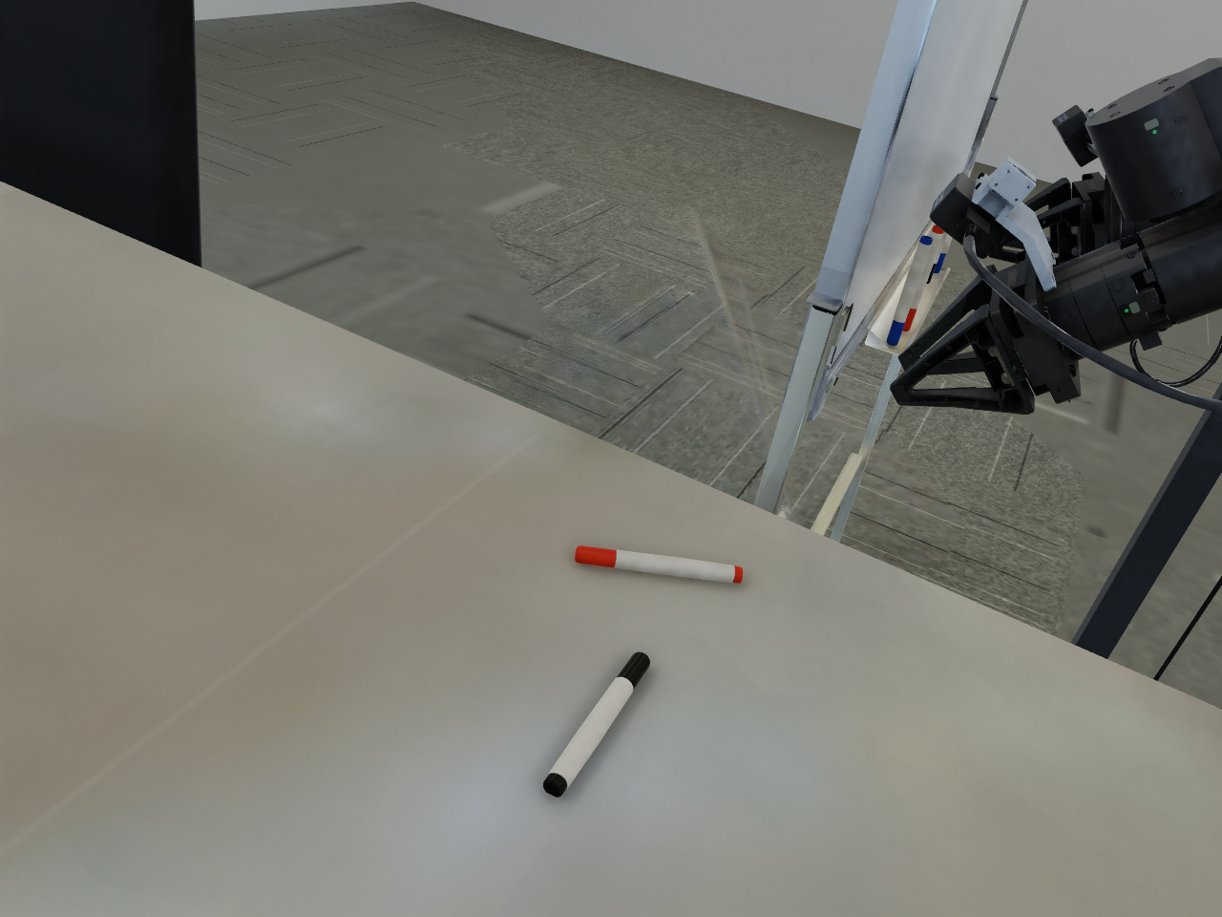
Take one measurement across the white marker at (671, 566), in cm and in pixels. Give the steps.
True size ≈ 7.6 cm
Opposite edges: (615, 559), (742, 575)
Size in the image = √((742 - 615)² + (575 - 559)²) = 128 px
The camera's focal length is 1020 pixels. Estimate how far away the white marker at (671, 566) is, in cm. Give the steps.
Depth = focal length · true size / size in the image = 1020 · 7.6 / 128 = 60.6 cm
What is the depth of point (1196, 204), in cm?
53.7
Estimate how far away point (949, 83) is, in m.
0.85
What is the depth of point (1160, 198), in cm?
53.5
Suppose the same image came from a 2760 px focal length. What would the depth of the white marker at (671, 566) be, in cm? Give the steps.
Depth = focal length · true size / size in the image = 2760 · 7.6 / 128 = 163.9 cm
